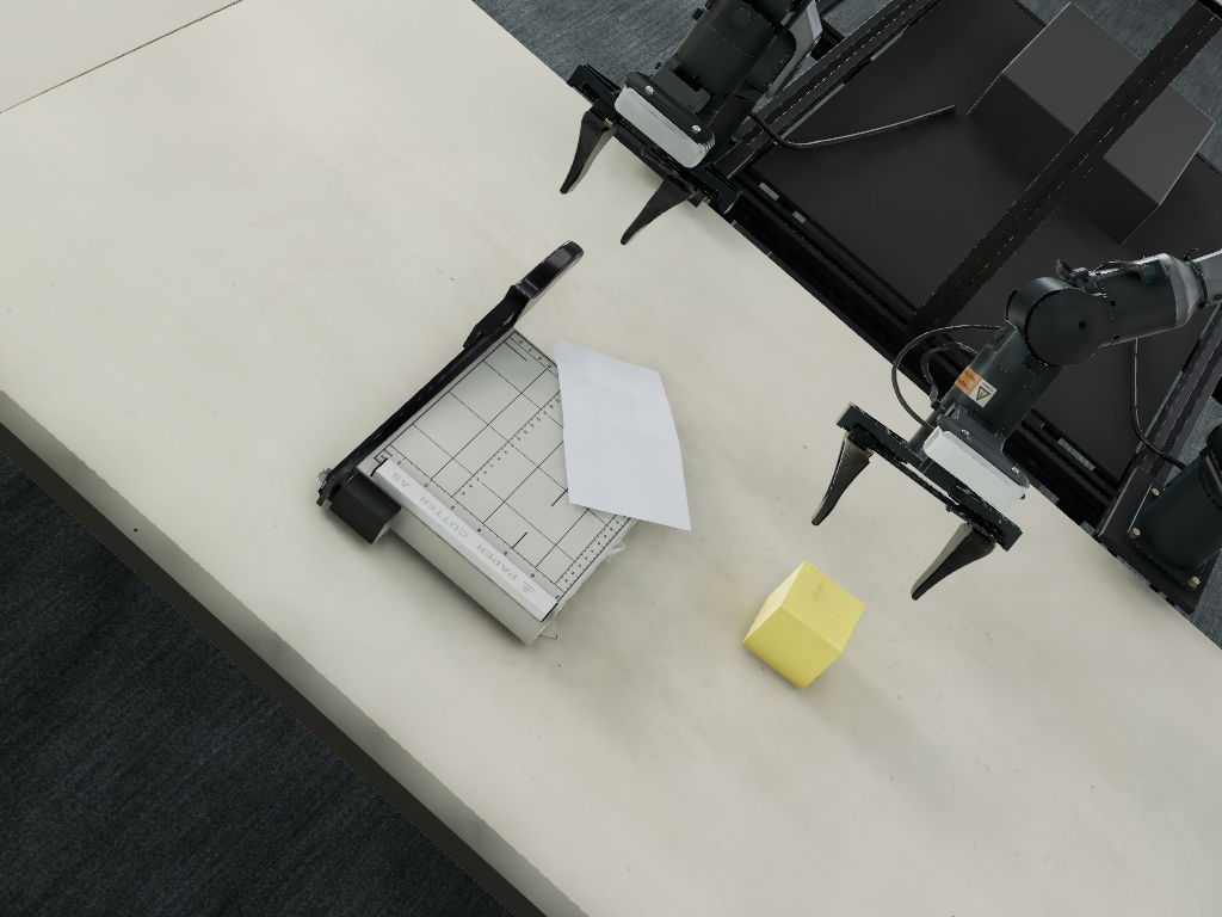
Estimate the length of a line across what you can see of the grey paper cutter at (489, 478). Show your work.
Real size ≈ 18.3 cm
Opposite edges: (409, 409), (594, 569)
Size in pixels = √((594 - 409)² + (569 - 409)²) = 245 px
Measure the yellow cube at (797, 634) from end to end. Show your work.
Real size ≈ 8.2 cm
Opposite edges: (773, 667), (836, 583)
Size in pixels = √((836 - 773)² + (667 - 583)²) = 105 px
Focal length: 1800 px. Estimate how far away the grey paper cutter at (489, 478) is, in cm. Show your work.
Depth = focal length · real size / size in pixels = 1800 · 18.3 / 245 = 134.4 cm
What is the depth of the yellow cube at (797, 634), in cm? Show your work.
Depth = focal length · real size / size in pixels = 1800 · 8.2 / 105 = 140.6 cm
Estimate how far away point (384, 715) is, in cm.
122.0
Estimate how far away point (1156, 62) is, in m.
1.514
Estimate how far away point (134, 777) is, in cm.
193.7
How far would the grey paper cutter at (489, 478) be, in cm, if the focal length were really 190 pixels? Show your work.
Depth = focal length · real size / size in pixels = 190 · 18.3 / 245 = 14.2 cm
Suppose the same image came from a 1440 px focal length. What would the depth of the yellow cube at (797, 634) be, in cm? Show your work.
Depth = focal length · real size / size in pixels = 1440 · 8.2 / 105 = 112.5 cm
